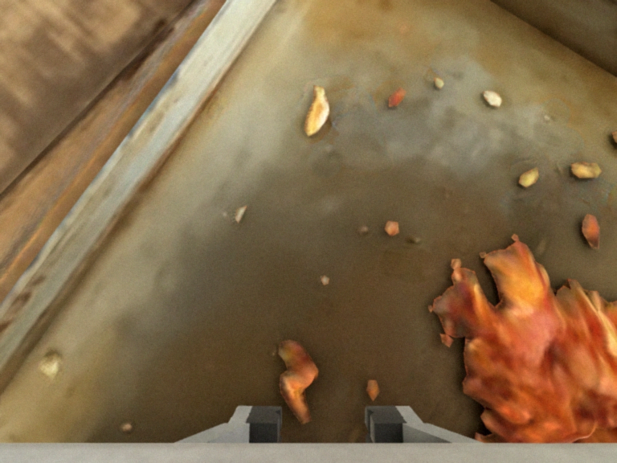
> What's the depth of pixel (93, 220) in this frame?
Looks like 130 millimetres.
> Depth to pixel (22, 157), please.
Depth: 148 millimetres.
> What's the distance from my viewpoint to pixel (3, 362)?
I'd say 128 millimetres.
